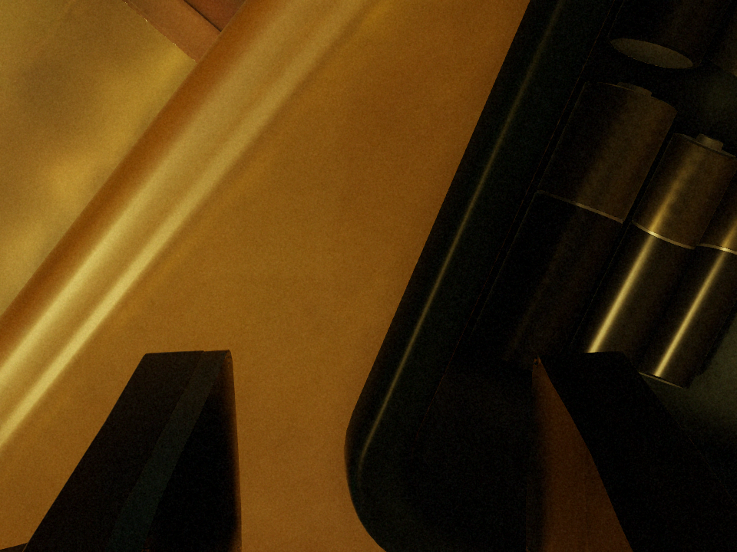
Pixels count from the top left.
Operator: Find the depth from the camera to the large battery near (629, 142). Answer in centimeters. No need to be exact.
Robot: 15 centimeters
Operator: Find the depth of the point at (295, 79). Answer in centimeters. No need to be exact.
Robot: 16 centimeters
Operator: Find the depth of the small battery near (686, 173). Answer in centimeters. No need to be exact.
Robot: 16 centimeters
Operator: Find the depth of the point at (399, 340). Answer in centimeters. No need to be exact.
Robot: 12 centimeters
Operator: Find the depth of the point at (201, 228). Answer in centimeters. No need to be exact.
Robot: 17 centimeters
